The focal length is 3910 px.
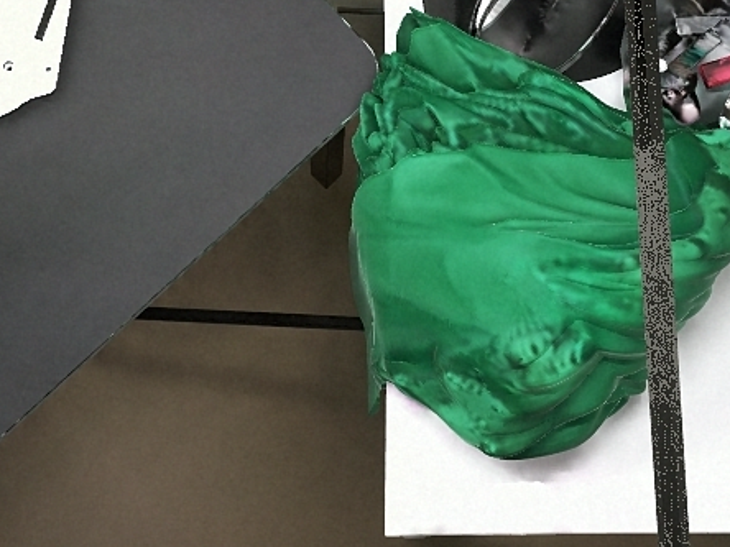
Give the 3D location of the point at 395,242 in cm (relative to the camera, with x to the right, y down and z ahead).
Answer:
(3.4, -3.5, 436.6)

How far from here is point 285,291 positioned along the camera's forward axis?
5.155m

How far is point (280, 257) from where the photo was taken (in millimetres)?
5161

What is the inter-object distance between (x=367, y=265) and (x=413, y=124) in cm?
16.9

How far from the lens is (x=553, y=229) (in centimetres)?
427.3

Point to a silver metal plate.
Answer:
(5, 12)

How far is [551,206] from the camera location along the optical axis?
431.8cm

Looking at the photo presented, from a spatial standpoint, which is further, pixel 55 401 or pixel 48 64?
pixel 55 401

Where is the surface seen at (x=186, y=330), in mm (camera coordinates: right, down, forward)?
(-235, 76, 5149)

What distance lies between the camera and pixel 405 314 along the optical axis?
14.358ft

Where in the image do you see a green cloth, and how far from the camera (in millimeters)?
(477, 202), 4319 millimeters

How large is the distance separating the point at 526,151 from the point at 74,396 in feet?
3.302

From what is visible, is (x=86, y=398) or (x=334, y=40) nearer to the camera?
(x=334, y=40)

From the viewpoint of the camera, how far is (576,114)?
437.3cm

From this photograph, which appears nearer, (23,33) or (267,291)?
(23,33)

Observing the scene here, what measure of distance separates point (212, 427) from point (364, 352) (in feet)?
0.730

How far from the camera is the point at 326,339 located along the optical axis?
514.8cm

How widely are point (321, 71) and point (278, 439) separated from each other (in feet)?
2.603

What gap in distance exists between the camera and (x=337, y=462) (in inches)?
201.89
